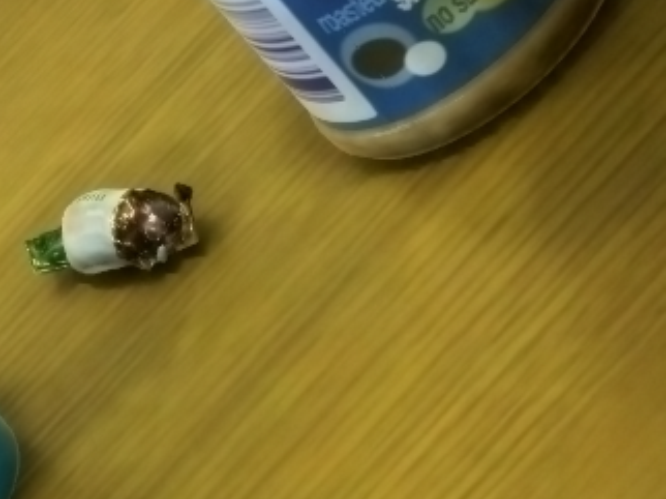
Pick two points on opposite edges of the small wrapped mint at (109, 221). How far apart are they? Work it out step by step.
Actual span ≈ 1.8 cm
Opposite edges: (107, 188), (114, 268)
Apparent span = √((114 − 107)² + (268 − 188)²) = 80 px
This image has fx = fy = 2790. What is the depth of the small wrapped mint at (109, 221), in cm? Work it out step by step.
Distance = focal length × actual span / apparent span = 2790 × 1.8 / 80 = 62.8 cm
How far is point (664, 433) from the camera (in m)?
0.459
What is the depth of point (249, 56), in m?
0.660
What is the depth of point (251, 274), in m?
0.589
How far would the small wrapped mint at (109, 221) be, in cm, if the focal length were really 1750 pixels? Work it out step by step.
Distance = focal length × actual span / apparent span = 1750 × 1.8 / 80 = 39.4 cm
